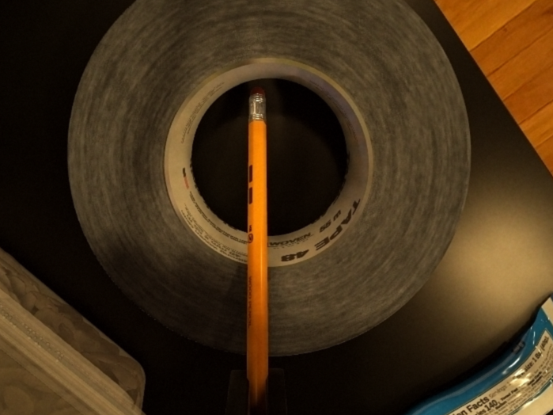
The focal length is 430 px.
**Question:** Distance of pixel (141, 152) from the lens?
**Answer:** 16.3 cm.

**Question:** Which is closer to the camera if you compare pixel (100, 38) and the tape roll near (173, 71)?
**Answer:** The tape roll near (173, 71).

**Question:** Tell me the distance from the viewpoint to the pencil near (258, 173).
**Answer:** 17.6 cm.

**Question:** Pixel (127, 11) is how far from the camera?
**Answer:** 15.6 cm.

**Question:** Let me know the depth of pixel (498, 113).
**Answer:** 20.9 cm.

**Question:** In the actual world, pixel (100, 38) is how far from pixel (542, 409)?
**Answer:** 28.6 cm.

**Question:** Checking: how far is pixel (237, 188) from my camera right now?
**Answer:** 21.4 cm.

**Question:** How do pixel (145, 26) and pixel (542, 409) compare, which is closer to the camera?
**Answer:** Pixel (145, 26).

